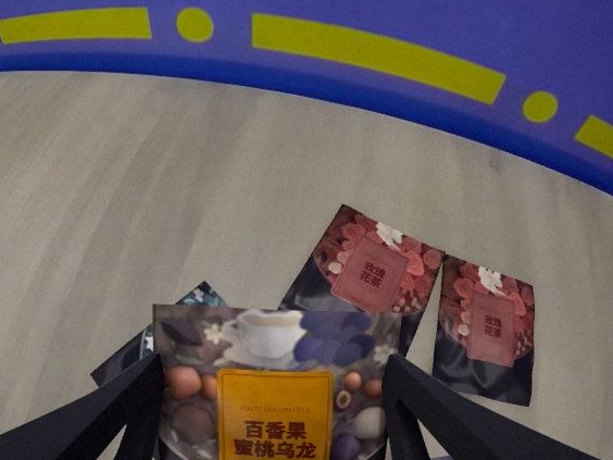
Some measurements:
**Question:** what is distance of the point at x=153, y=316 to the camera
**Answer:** 10.9 centimeters

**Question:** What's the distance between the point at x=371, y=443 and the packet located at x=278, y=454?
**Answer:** 3.2 centimeters

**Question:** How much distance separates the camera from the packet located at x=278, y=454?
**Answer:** 10.5 centimeters

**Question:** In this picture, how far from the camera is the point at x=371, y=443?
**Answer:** 11.1 centimeters

